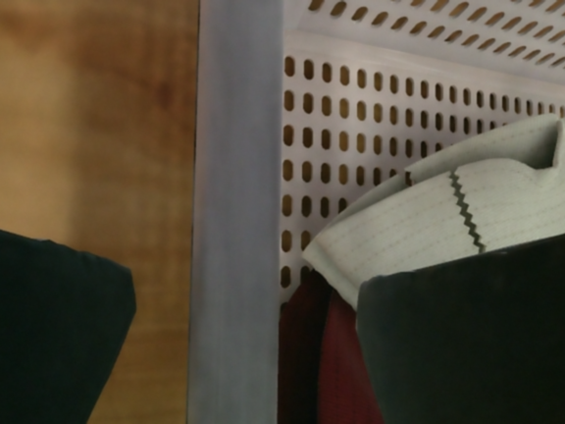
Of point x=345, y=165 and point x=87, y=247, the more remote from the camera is point x=345, y=165.
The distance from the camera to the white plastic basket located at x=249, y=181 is 0.056 m.
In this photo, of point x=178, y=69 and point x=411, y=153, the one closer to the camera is point x=178, y=69.
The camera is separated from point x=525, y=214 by 0.121 m.
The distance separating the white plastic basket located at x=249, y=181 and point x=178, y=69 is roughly 0.124 m.
